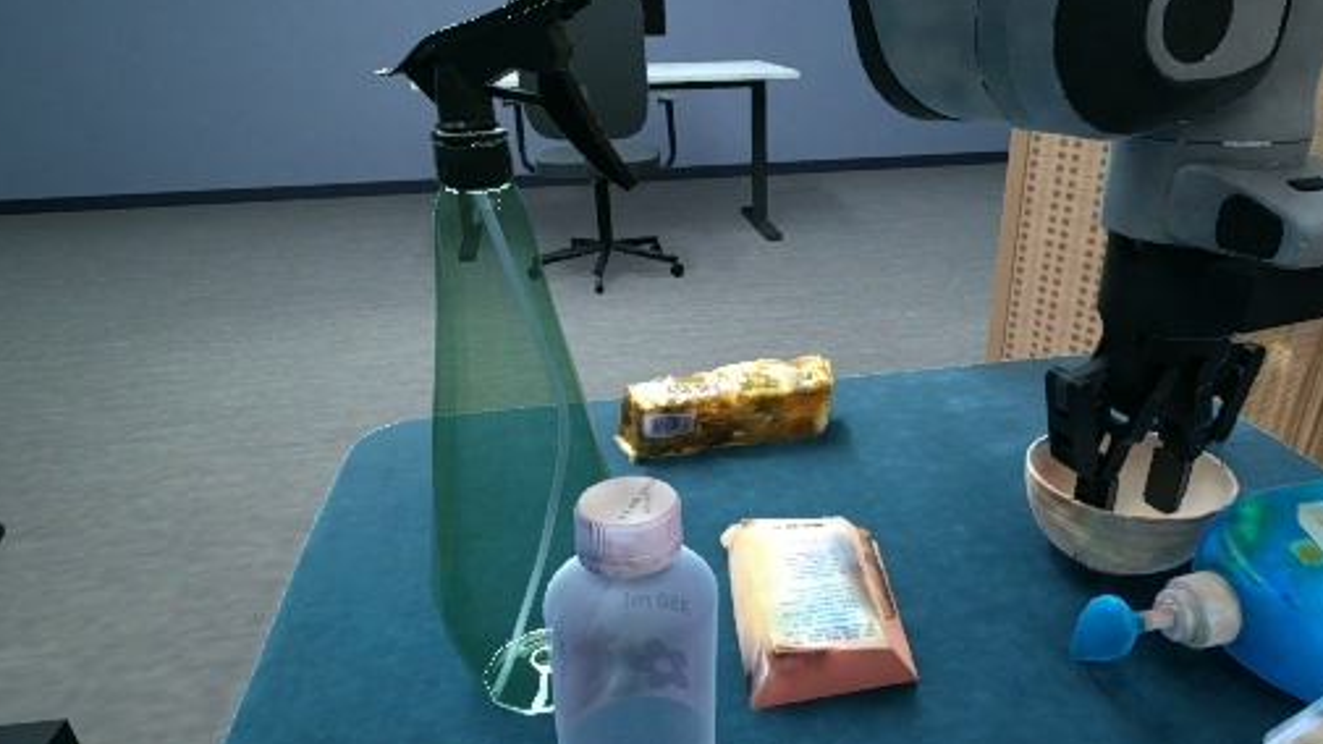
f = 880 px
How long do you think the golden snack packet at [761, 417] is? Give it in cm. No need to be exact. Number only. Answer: 16
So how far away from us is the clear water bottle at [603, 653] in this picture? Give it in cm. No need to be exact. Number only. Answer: 26
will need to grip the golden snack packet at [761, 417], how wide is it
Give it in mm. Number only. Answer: 62
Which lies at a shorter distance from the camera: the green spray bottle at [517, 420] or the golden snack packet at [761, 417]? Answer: green spray bottle
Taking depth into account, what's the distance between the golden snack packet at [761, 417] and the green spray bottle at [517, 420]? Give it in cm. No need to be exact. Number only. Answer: 32
